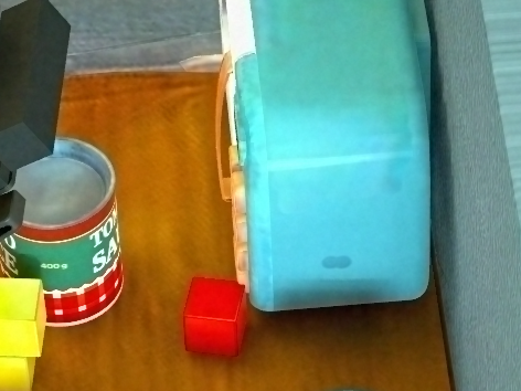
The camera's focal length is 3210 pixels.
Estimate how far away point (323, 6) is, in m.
1.698
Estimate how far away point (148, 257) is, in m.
1.790
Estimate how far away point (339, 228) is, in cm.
168.1
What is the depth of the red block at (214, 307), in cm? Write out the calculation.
Real span ≈ 4.0 cm
Edge pixels: (210, 353), (218, 279)
Span in pixels = √((218 − 210)² + (353 − 279)²) = 74 px
Distance = focal length × real span / span in pixels = 3210 × 4.0 / 74 = 173.5 cm
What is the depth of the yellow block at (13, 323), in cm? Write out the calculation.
Real span ≈ 4.1 cm
Edge pixels: (13, 355), (15, 278)
Span in pixels = √((15 − 13)² + (355 − 278)²) = 77 px
Distance = focal length × real span / span in pixels = 3210 × 4.1 / 77 = 170.9 cm
